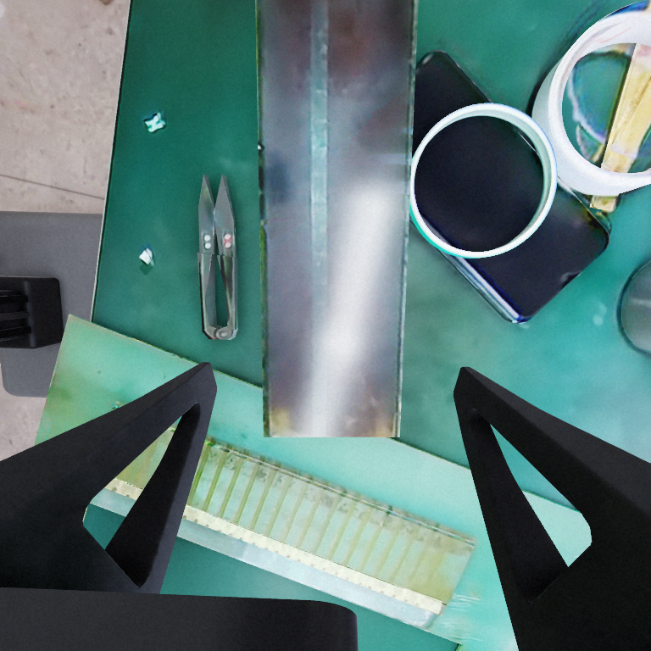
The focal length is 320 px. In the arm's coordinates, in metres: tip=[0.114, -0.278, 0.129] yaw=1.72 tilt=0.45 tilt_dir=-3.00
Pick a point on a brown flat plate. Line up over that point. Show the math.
Brown flat plate: at (336, 248)
Going straight down, the gripper lands at: (334, 353)
Error right in the image: about 0.001 m
Error up in the image: about 0.050 m
Image right, in the arm's axes = (cos(yaw), sin(yaw)) = (cos(1.72), sin(1.72)) = (-0.149, 0.989)
Image up, in the arm's axes = (-sin(yaw), cos(yaw)) = (-0.989, -0.149)
Move = error right * image right + error up * image up = 0.001 * (-0.149, 0.989) + 0.050 * (-0.989, -0.149) = (-0.050, -0.006) m
Target = tip + move = (0.114, -0.278) + (-0.050, -0.006) = (0.064, -0.284) m
Distance to move = sqrt((-0.050)^2 + (-0.006)^2) = 0.050 m
Lined up before moving (within 0.02 m)? 0.050 >= 0.02, so no
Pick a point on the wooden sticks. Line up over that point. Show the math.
Wooden sticks: at (643, 53)
Going straight down, the gripper lands at: (334, 353)
Error right in the image: about 0.171 m
Error up in the image: about 0.162 m
Image right, in the arm's axes = (cos(yaw), sin(yaw)) = (cos(1.72), sin(1.72)) = (-0.149, 0.989)
Image up, in the arm's axes = (-sin(yaw), cos(yaw)) = (-0.989, -0.149)
Move = error right * image right + error up * image up = 0.171 * (-0.149, 0.989) + 0.162 * (-0.989, -0.149) = (-0.186, 0.145) m
Target = tip + move = (0.114, -0.278) + (-0.186, 0.145) = (-0.072, -0.133) m
Distance to move = sqrt((-0.186)^2 + 0.145^2) = 0.236 m
Lined up before moving (within 0.02 m)? 0.236 >= 0.02, so no
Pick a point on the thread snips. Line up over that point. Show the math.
Thread snips: at (208, 225)
Going straight down, the gripper lands at: (334, 353)
Error right in the image: about -0.080 m
Error up in the image: about 0.070 m
Image right, in the arm's axes = (cos(yaw), sin(yaw)) = (cos(1.72), sin(1.72)) = (-0.149, 0.989)
Image up, in the arm's axes = (-sin(yaw), cos(yaw)) = (-0.989, -0.149)
Move = error right * image right + error up * image up = -0.080 * (-0.149, 0.989) + 0.070 * (-0.989, -0.149) = (-0.057, -0.090) m
Target = tip + move = (0.114, -0.278) + (-0.057, -0.090) = (0.057, -0.368) m
Distance to move = sqrt((-0.057)^2 + (-0.090)^2) = 0.107 m
Lined up before moving (within 0.02 m)? 0.107 >= 0.02, so no
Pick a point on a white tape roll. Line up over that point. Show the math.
White tape roll: at (573, 165)
Going straight down, the gripper lands at: (334, 353)
Error right in the image: about 0.128 m
Error up in the image: about 0.098 m
Image right, in the arm's axes = (cos(yaw), sin(yaw)) = (cos(1.72), sin(1.72)) = (-0.149, 0.989)
Image up, in the arm's axes = (-sin(yaw), cos(yaw)) = (-0.989, -0.149)
Move = error right * image right + error up * image up = 0.128 * (-0.149, 0.989) + 0.098 * (-0.989, -0.149) = (-0.116, 0.112) m
Target = tip + move = (0.114, -0.278) + (-0.116, 0.112) = (-0.002, -0.166) m
Distance to move = sqrt((-0.116)^2 + 0.112^2) = 0.161 m
Lined up before moving (within 0.02 m)? 0.161 >= 0.02, so no
